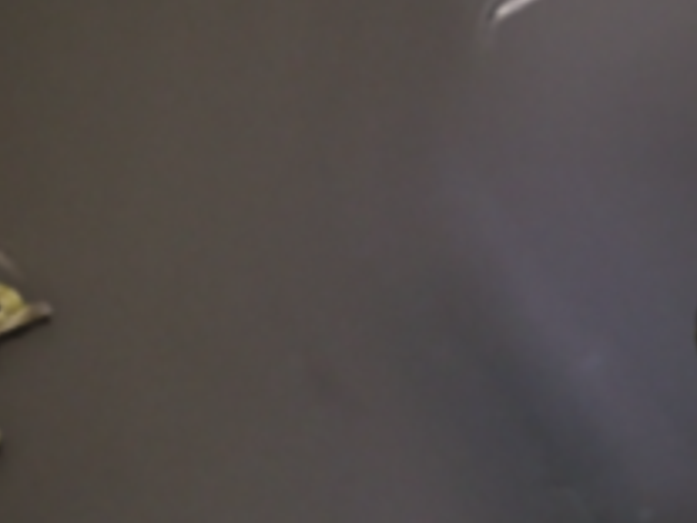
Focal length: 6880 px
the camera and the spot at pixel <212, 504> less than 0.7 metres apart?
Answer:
no
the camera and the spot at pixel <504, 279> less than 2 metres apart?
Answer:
yes
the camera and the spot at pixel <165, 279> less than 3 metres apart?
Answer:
yes
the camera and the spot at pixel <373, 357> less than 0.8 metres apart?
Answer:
no
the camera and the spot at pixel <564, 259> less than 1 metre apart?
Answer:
no
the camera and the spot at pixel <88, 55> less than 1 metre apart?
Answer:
no
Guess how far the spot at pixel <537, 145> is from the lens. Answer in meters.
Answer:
1.55 metres
